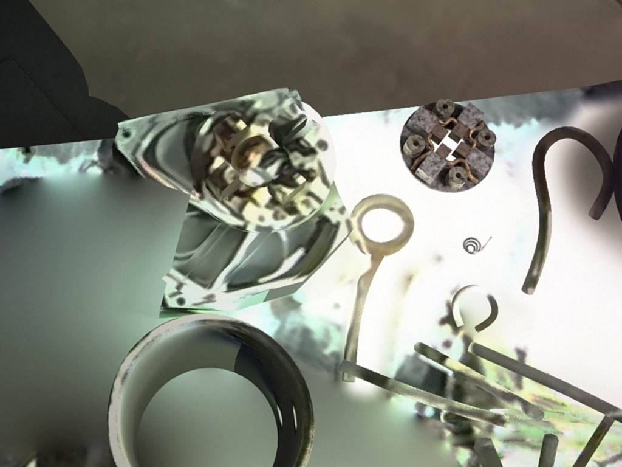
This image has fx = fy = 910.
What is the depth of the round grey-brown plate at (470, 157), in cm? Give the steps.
True span ≈ 6.2 cm
Edge pixels: (399, 141), (494, 149)
Span in the image = √((494 - 399)² + (149 - 141)²) = 95 px
Depth = focal length · true span / span in the image = 910 · 6.2 / 95 = 59.4 cm
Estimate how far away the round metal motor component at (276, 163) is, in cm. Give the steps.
True span ≈ 8.5 cm
Edge pixels: (190, 163), (336, 163)
Span in the image = 336 - 190 = 146 px
Depth = focal length · true span / span in the image = 910 · 8.5 / 146 = 53.0 cm
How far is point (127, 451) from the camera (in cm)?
41.4
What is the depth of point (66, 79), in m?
1.44
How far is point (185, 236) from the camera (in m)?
0.51
